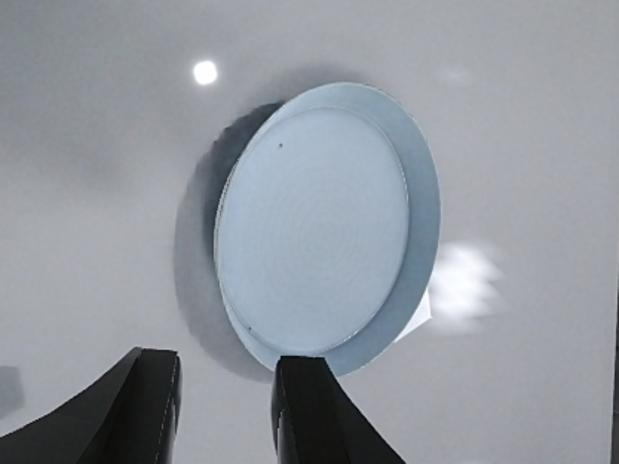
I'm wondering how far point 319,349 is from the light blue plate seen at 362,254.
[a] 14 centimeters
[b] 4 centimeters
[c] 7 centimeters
[c]
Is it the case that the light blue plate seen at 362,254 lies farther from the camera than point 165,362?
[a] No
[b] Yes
[b]
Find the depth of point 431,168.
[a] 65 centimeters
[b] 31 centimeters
[b]
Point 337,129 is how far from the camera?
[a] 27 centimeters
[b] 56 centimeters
[a]
